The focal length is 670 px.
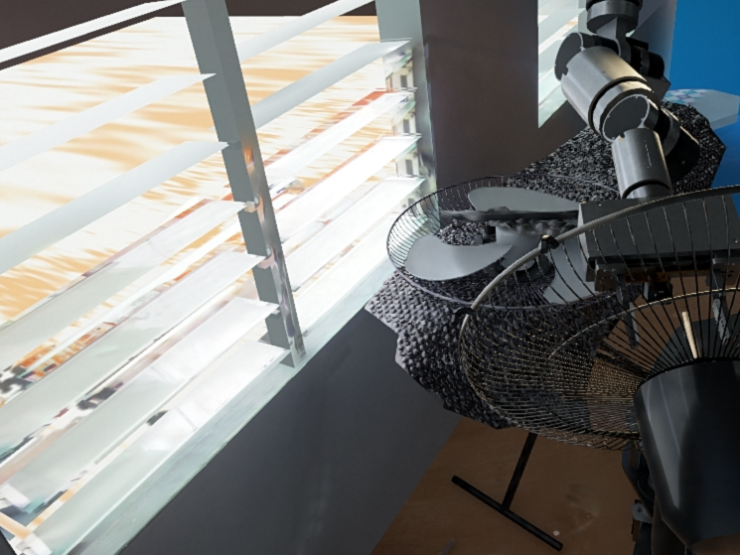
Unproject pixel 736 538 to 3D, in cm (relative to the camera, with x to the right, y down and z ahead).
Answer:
(26.7, 19.0, 48.8)

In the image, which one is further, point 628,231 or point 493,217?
point 493,217

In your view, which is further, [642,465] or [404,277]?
[642,465]

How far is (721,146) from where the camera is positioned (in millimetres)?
1448

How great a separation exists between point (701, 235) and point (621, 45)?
1.454ft

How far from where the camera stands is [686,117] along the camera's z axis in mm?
1531

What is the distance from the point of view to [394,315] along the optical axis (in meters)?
1.070

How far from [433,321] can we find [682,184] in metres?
0.648

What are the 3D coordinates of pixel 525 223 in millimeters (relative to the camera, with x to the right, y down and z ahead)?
(247, -84, 1057)

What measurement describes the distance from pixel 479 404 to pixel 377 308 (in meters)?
0.230

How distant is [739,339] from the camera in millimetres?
1470

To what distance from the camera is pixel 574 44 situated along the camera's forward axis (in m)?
0.978

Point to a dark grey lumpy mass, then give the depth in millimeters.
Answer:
[520, 225], 1048 millimeters

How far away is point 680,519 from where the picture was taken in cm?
51.2

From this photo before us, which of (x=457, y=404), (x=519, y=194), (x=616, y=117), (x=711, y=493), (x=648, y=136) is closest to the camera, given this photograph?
(x=711, y=493)

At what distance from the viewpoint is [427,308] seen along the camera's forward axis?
105.8cm

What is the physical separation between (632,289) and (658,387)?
2.137 feet

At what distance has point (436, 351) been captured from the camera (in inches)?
39.61
